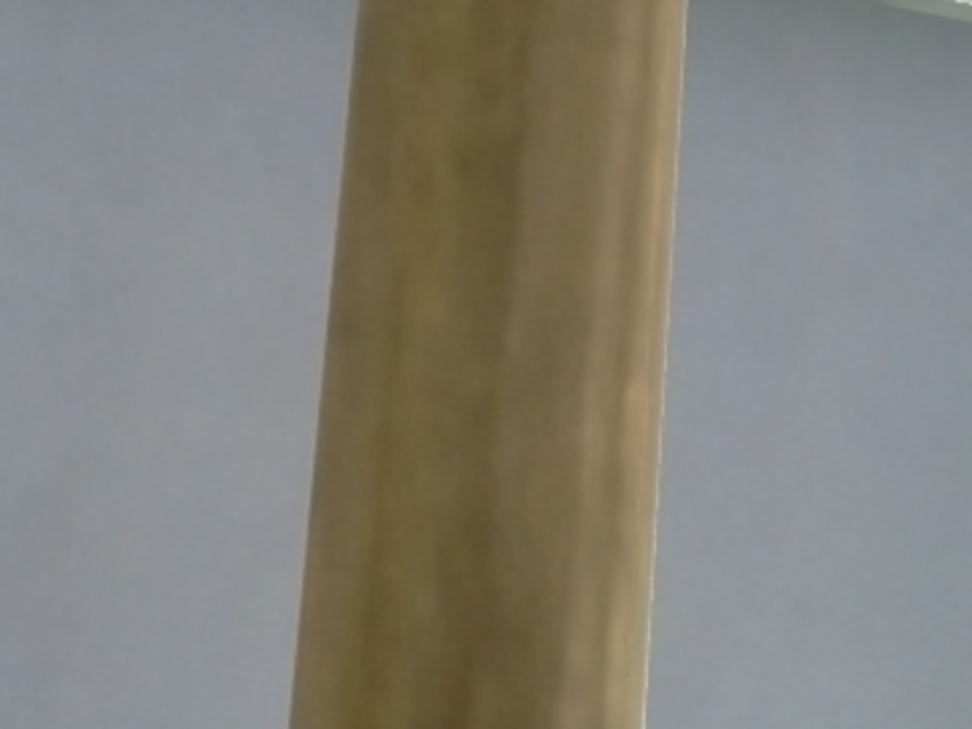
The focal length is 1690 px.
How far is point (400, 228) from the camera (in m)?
0.13
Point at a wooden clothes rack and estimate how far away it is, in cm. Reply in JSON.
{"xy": [525, 90], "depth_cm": 12.9}
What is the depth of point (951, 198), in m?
0.49
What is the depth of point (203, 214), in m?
0.44
